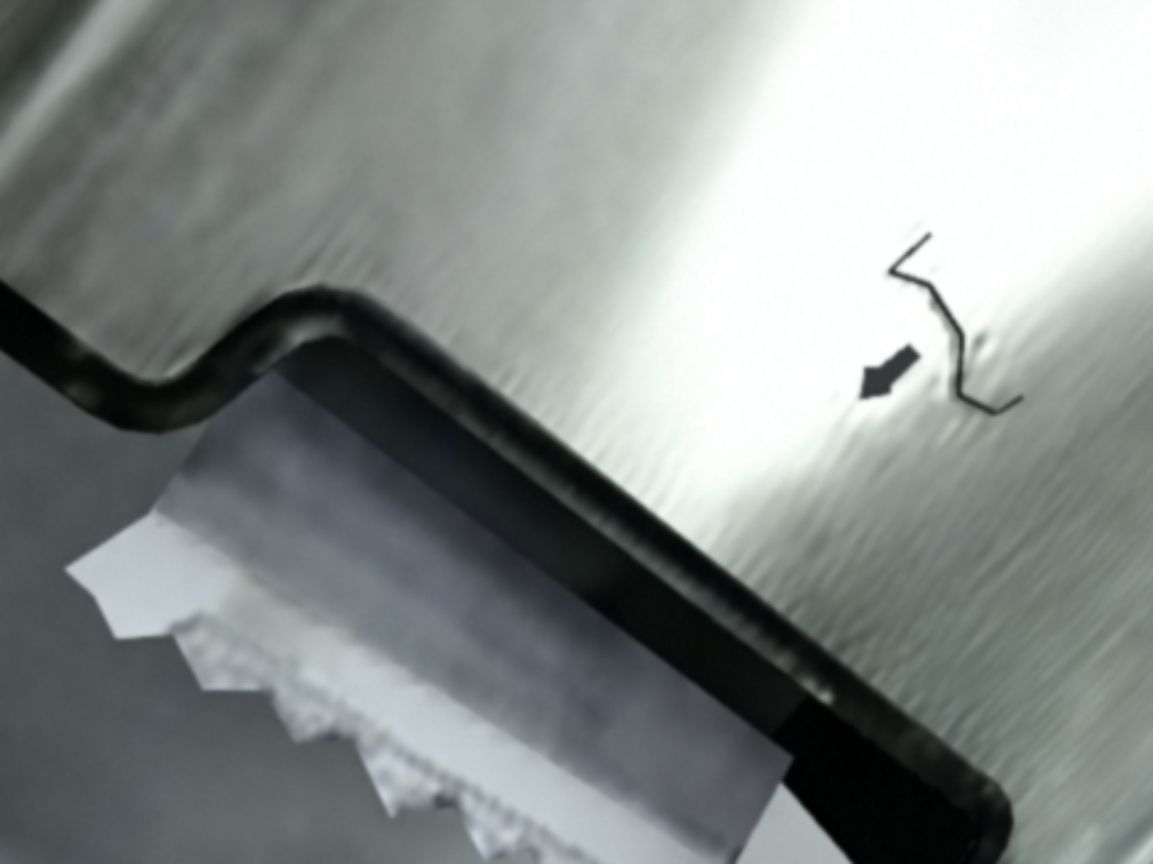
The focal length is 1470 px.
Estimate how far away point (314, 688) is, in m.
0.338
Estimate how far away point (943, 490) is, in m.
0.289
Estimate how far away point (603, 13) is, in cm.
24.4
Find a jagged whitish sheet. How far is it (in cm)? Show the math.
Position in the image: (458, 669)
Endpoints: (365, 765), (522, 555)
Size in pixels = √((522 − 365)² + (765 − 555)²) = 262 px
Actual size ≈ 6.2 cm
Depth = focal length × actual size / size in pixels = 1470 × 6.2 / 262 = 34.8 cm
